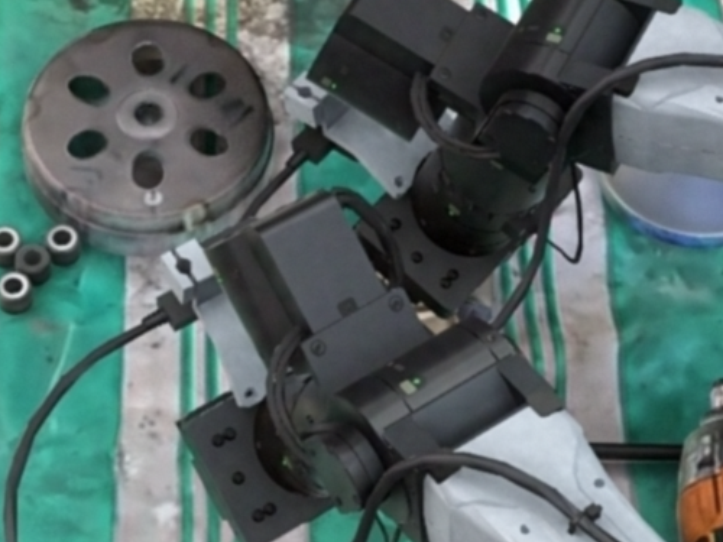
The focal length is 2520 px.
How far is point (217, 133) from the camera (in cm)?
136.7
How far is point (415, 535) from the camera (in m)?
0.973
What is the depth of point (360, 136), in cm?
125.1
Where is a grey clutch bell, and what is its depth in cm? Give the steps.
Position in the image: (140, 125)
Edges: (21, 138), (274, 138)
Size in the image = 274 - 21 = 253 px
Physical size ≈ 13.6 cm
Depth = focal length × physical size / size in the image = 2520 × 13.6 / 253 = 135.5 cm
